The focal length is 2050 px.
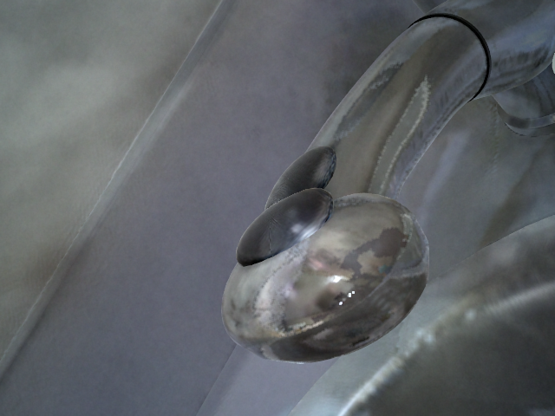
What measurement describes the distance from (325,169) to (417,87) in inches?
2.38

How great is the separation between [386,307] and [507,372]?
0.208 m

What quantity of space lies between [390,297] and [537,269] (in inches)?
7.08

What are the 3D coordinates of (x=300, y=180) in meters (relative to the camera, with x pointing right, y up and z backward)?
(0.006, 0.007, -0.512)

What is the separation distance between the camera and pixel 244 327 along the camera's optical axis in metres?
0.493

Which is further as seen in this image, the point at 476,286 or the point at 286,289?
the point at 476,286

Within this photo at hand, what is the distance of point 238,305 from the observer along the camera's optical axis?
1.625 ft

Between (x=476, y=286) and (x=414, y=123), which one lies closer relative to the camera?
(x=414, y=123)

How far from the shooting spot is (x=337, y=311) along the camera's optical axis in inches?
18.97

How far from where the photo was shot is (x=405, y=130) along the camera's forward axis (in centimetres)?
54.6

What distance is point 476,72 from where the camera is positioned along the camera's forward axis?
23.79 inches

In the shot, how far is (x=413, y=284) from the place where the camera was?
1.614 ft

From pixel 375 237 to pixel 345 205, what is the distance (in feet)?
0.048

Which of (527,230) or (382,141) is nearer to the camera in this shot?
(382,141)

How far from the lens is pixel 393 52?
1.912 ft

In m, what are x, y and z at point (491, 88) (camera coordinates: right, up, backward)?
(0.065, 0.036, -0.627)

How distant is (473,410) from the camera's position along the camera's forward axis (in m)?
0.691

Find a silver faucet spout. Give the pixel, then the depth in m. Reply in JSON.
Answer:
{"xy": [312, 244], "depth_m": 0.489}
